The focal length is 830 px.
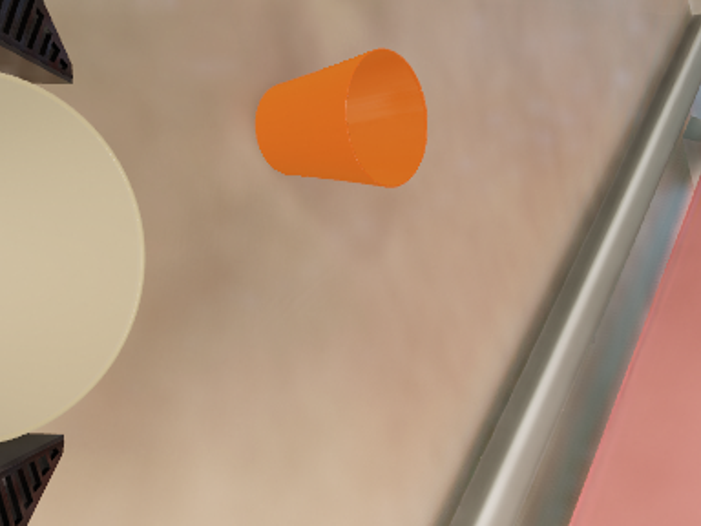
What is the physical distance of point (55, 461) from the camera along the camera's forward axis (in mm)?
187

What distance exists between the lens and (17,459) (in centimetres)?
17.0

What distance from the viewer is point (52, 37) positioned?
7.11 inches

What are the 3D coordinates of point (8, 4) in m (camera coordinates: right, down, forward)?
(-0.066, -0.050, 0.162)

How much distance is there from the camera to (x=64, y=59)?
187mm

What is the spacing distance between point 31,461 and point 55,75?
82 mm

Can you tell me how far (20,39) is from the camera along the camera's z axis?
167 millimetres

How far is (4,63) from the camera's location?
17.3 centimetres

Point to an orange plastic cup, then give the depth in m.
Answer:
(376, 108), 0.529 m

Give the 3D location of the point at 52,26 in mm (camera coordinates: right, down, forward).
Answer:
(-64, -51, 181)

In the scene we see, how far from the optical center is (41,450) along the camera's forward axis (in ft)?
0.591

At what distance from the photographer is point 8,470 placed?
16.6cm

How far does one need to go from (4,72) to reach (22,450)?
0.081 meters
